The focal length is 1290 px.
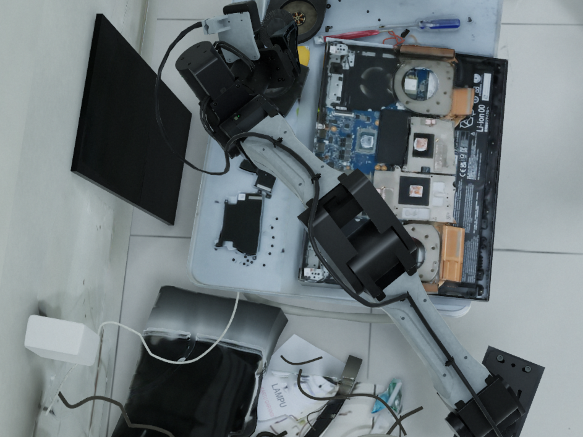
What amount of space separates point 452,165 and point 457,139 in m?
0.050

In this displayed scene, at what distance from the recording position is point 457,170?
183.8 centimetres

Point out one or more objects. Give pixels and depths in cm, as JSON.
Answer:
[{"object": "white box", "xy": [80, 345], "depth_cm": 166.5}, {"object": "black rectangular panel", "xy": [114, 164], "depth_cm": 193.9}, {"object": "black cover plate", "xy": [238, 209], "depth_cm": 187.9}, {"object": "dark cable", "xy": [91, 397], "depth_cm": 185.4}, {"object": "laptop internals", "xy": [413, 198], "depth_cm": 181.5}]

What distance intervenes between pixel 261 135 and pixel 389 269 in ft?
0.760

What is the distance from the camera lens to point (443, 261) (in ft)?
5.874

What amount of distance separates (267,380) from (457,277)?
43.2 cm

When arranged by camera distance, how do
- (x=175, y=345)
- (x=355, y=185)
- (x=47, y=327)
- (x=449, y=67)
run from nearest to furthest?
1. (x=355, y=185)
2. (x=47, y=327)
3. (x=449, y=67)
4. (x=175, y=345)

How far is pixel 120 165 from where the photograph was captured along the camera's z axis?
6.437ft

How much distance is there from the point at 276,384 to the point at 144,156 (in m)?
0.420

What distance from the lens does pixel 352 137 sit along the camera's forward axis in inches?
73.13

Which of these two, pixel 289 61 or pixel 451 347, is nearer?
pixel 451 347

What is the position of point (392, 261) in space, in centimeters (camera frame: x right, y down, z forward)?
(11.7, 5.0, 151.2)

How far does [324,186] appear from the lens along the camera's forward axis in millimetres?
1502

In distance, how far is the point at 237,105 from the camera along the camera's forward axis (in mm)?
1680

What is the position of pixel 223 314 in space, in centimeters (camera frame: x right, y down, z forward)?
(-10.5, 14.9, 200.5)

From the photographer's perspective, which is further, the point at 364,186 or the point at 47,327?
the point at 47,327

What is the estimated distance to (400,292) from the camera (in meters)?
1.527

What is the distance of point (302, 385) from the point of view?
6.770 ft
